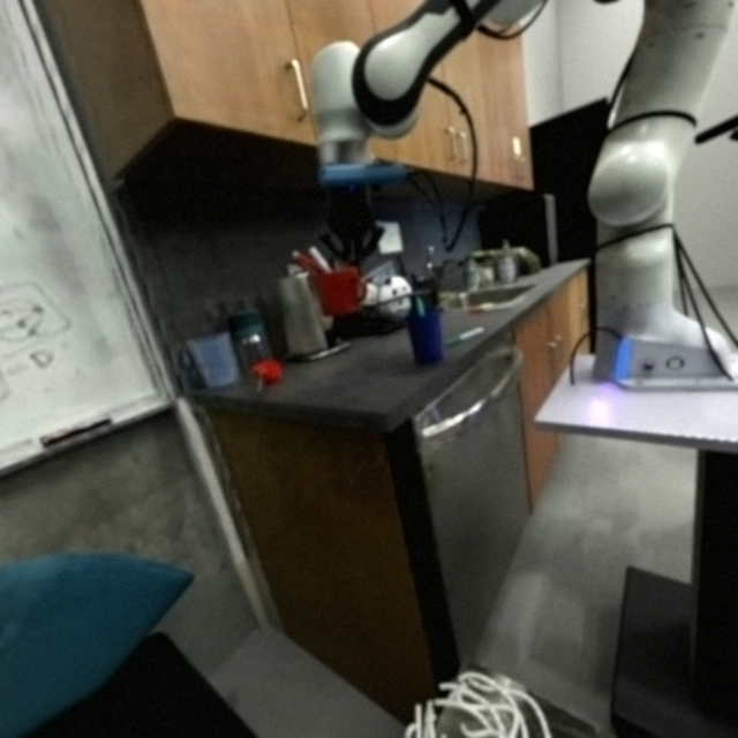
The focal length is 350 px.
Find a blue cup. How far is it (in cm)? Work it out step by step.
Pixel: (430, 347)
Edges: (422, 314), (432, 363)
Size in the image = √((432 - 422)² + (363 - 314)²) = 50 px
True size ≈ 10.1 cm
Depth = focal length × true size / size in the image = 350 × 10.1 / 50 = 70.7 cm
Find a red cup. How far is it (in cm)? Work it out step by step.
Pixel: (338, 292)
Edges: (316, 298), (367, 285)
Size in the image = √((367 - 316)² + (298 - 285)²) = 53 px
True size ≈ 10.1 cm
Depth = focal length × true size / size in the image = 350 × 10.1 / 53 = 66.7 cm
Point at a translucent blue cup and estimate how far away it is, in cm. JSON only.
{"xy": [217, 375], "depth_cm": 85.8}
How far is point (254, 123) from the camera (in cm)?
69.0
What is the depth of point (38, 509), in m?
0.765
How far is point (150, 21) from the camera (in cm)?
54.6
